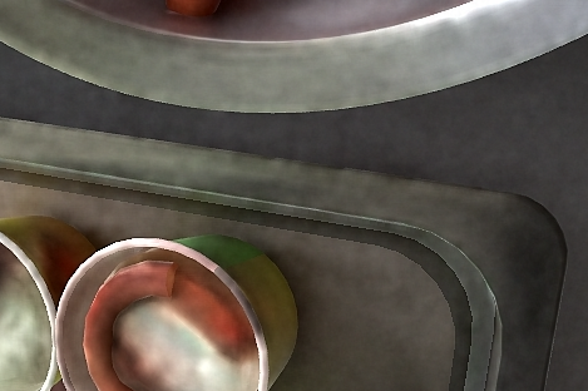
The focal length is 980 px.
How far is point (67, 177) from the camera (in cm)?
42.3
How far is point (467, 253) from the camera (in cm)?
29.8
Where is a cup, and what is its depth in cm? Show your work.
Pixel: (188, 311)
Endpoints: (55, 319), (297, 331)
Size in pixels = √((297 − 55)² + (331 − 319)²) = 242 px
Real size ≈ 9.4 cm
Distance from the camera = focal length × real size / size in pixels = 980 × 9.4 / 242 = 38.1 cm
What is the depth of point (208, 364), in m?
0.360
